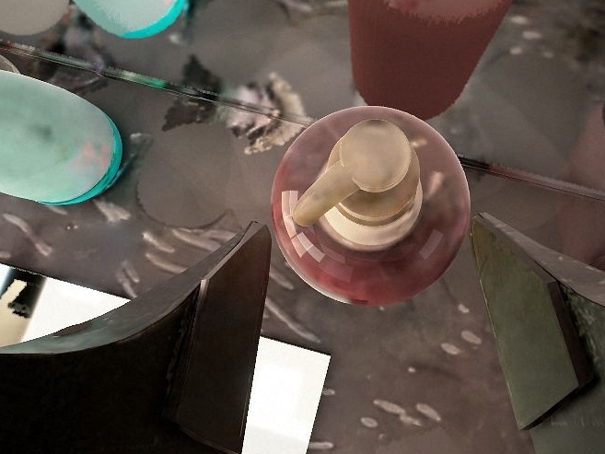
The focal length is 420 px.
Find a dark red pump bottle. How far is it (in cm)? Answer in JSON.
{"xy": [399, 234], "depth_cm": 16.9}
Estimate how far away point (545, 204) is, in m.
0.34
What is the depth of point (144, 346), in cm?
7.1
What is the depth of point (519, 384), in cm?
11.0
